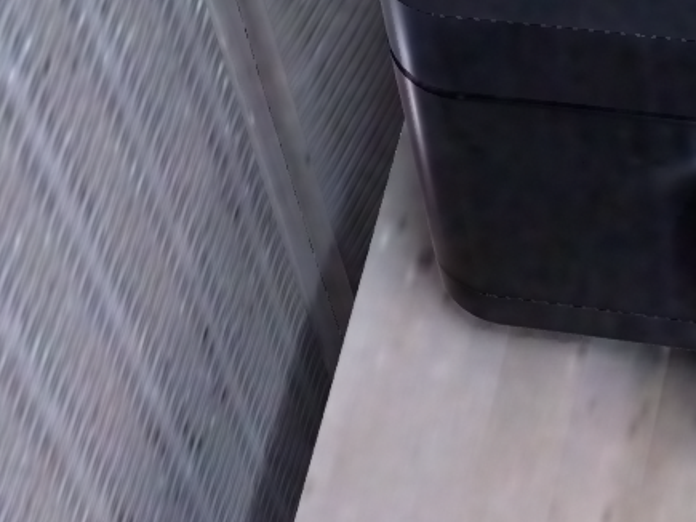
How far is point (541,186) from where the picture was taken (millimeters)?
978mm.

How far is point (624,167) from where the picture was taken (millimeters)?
955mm.

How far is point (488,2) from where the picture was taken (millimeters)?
896mm.

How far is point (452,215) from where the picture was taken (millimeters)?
1014mm.

